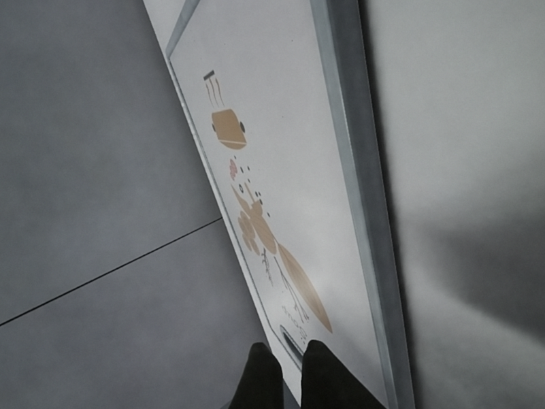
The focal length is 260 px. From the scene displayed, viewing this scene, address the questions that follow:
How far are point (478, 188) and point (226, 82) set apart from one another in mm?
126

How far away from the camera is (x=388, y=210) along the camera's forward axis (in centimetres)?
9.9

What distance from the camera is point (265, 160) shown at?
0.146 metres

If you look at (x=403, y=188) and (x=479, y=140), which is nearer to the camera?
(x=479, y=140)

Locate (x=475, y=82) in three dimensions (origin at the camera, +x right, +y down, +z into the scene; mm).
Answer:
(44, -27, 59)

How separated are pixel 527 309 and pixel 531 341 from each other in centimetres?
1.1

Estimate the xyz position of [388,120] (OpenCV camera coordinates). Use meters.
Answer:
(0.035, -0.026, 0.081)

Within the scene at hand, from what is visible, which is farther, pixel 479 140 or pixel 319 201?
pixel 319 201

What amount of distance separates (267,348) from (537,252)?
68 millimetres

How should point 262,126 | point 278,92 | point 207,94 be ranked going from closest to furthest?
point 278,92
point 262,126
point 207,94

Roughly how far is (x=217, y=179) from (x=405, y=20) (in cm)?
22.8

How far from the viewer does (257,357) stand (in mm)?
68

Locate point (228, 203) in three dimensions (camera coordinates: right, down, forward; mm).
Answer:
(-48, -2, 278)

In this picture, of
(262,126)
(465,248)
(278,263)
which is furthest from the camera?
(278,263)

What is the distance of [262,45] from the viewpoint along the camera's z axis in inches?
3.93

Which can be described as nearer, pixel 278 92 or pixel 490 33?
pixel 490 33

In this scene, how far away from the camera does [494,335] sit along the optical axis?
3.34 inches

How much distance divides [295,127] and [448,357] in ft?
0.344

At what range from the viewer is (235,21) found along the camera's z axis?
10.9 cm

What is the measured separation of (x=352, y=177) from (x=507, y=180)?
0.037 m

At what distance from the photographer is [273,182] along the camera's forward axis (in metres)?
0.148

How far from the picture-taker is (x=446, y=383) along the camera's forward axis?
0.115 meters

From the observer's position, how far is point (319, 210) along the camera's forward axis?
4.67 inches
